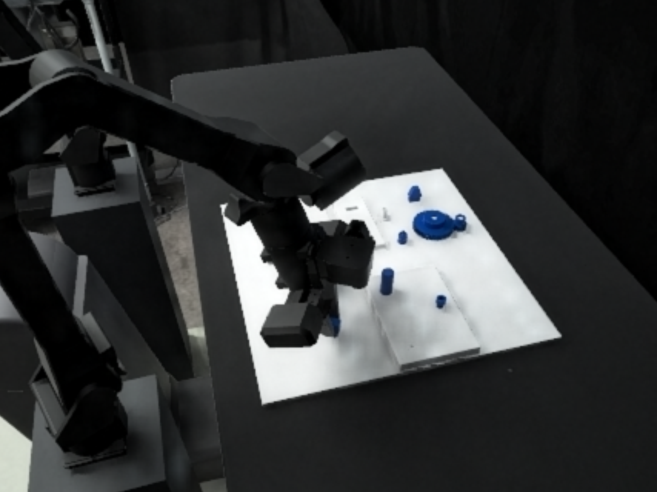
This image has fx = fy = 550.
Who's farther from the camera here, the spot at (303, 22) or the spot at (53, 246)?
the spot at (303, 22)
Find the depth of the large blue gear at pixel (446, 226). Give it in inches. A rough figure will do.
33 inches
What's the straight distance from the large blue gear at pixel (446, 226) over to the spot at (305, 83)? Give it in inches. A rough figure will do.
22 inches
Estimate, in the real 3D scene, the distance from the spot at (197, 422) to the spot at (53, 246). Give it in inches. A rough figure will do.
18 inches
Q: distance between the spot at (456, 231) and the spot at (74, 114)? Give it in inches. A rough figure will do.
23 inches
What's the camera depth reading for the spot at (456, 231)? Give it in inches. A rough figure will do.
33 inches
